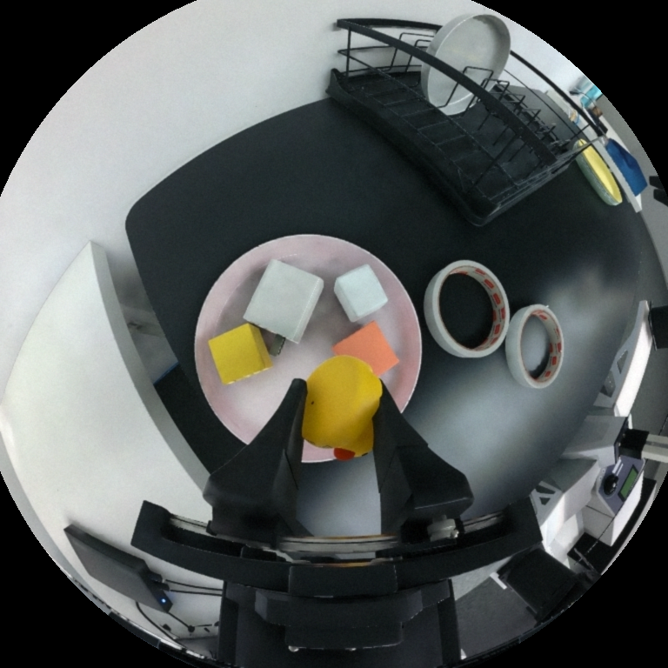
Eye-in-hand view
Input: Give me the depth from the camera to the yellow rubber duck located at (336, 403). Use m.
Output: 0.104 m
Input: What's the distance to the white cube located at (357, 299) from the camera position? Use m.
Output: 0.175 m
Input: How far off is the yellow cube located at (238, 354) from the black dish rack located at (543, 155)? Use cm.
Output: 28.5 cm
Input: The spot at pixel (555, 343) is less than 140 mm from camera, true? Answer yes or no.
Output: no
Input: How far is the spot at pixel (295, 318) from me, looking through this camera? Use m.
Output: 0.177 m
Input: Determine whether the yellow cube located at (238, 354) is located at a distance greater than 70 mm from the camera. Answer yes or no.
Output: yes
